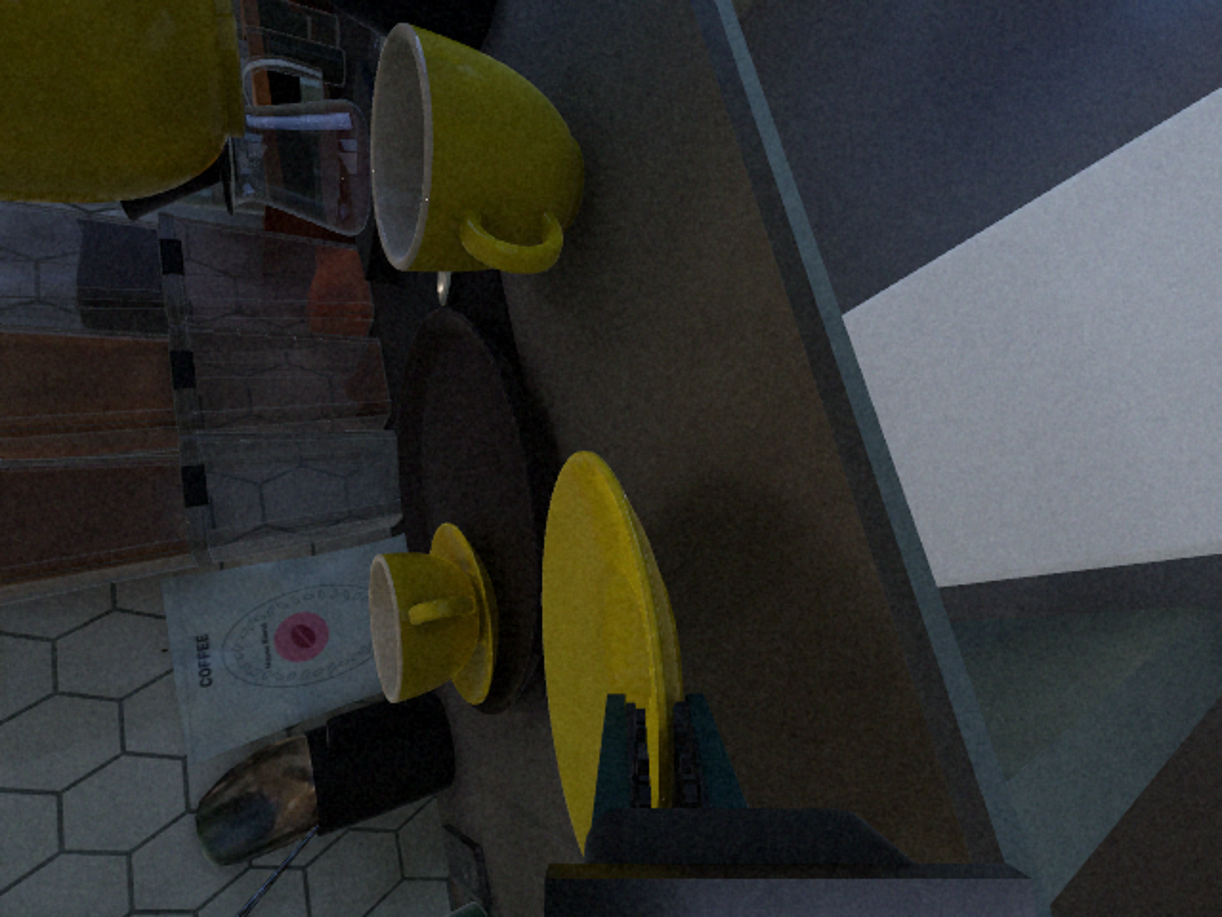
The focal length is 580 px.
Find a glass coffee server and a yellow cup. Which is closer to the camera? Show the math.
Glass coffee server: pixel (331, 176), depth ≈ 45.0 cm
Yellow cup: pixel (434, 633), depth ≈ 35.2 cm
Depths: 35.2 < 45.0
Answer: yellow cup
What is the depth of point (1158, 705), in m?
0.565
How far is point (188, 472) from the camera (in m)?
0.485
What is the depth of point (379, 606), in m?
0.418
